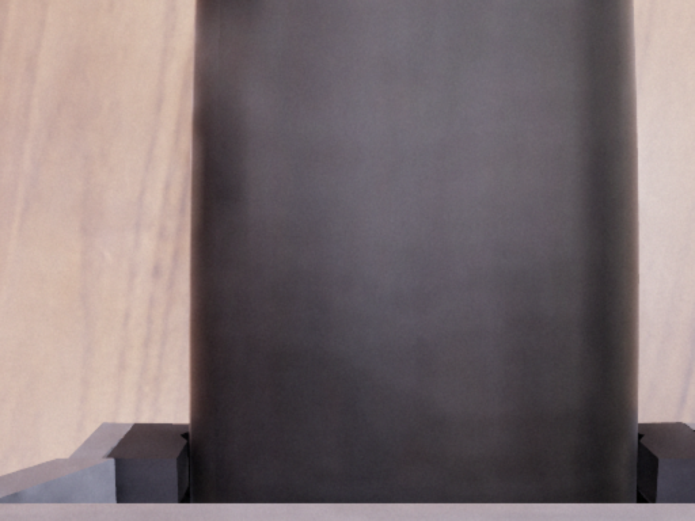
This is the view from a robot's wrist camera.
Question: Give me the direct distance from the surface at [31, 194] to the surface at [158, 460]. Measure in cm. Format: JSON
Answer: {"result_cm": 14.8}

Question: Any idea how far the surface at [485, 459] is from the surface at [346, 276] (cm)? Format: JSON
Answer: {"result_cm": 2.9}

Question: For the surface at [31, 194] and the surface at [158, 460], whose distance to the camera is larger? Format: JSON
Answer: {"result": "surface at [31, 194]"}

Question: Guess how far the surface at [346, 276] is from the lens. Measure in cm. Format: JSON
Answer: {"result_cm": 9.5}

